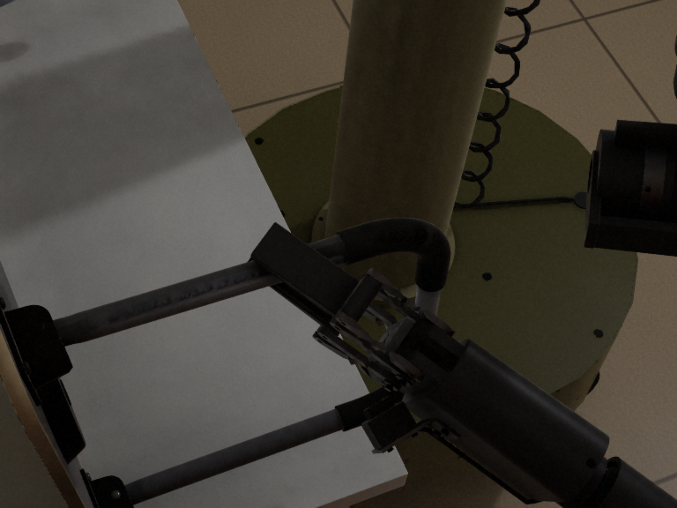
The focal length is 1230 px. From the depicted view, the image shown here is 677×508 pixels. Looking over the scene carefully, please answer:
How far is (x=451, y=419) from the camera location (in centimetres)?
66.2

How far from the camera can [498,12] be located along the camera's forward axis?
4.020 feet

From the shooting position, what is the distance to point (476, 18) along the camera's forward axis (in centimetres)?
120.0

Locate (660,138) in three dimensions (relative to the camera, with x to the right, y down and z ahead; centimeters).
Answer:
(21.0, -7.5, 79.8)

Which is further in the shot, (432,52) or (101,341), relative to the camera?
(432,52)

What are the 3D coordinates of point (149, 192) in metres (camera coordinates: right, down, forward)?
(-0.171, -0.055, 1.107)

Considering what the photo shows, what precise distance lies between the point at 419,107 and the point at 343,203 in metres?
0.23

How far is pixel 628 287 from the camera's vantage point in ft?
5.34

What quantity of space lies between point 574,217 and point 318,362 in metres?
0.76

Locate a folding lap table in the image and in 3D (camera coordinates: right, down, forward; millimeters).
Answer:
[44,415], at (-168, 93, 702)

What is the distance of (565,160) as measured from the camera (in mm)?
1745

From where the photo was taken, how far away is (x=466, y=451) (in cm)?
71.0

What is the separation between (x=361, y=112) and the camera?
1.34m

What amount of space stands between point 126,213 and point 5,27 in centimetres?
26.0

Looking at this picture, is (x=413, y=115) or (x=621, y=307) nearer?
(x=413, y=115)

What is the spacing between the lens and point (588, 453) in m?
0.65

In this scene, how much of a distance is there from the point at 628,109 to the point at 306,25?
2.055 ft

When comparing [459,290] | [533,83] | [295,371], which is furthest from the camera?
[533,83]
